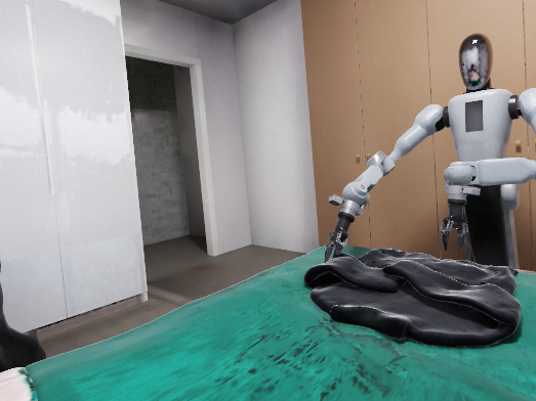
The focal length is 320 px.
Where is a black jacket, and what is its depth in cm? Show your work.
Location: (412, 288)
Edge pixels: (303, 279), (520, 313)
Apparent size = √((520 − 303)² + (313 − 279)²) = 220 px
True size ≈ 61.5 cm
Depth = focal length × true size / apparent size = 320 × 61.5 / 220 = 89.5 cm
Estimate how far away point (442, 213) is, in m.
2.052
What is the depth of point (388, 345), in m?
0.741
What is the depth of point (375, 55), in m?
2.238
